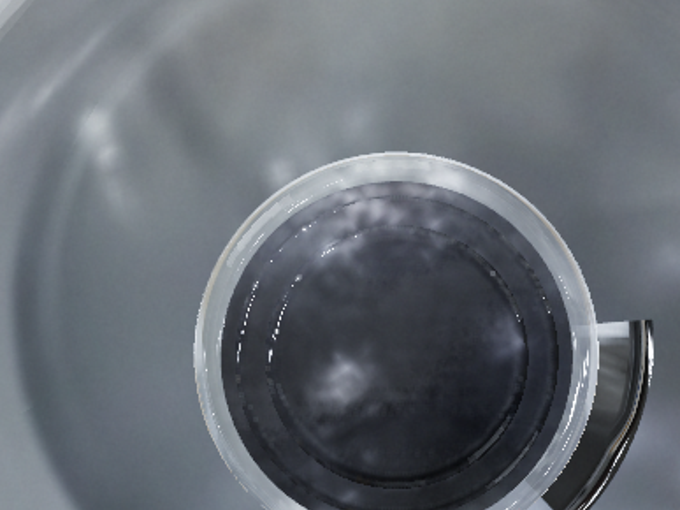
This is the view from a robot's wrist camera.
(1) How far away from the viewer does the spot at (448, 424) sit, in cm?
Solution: Roughly 8.0 centimetres.
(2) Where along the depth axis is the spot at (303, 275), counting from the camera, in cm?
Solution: The depth is 8.1 centimetres.
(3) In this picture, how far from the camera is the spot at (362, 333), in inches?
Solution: 3.2 inches.
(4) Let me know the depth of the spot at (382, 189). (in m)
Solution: Depth: 0.079 metres.
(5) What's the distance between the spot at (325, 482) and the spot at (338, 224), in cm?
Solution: Best guess: 1.9 centimetres.
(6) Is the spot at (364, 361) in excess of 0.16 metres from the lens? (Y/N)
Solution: N.
